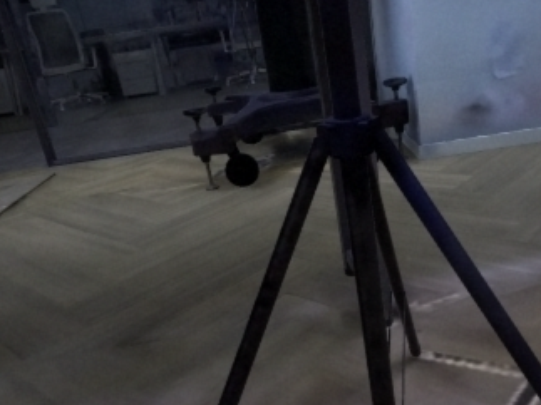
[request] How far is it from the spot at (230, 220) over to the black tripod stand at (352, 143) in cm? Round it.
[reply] 124 centimetres
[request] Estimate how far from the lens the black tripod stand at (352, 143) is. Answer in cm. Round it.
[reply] 41 centimetres
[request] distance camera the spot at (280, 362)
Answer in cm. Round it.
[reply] 88 centimetres
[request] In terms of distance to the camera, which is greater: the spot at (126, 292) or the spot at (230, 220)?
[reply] the spot at (230, 220)
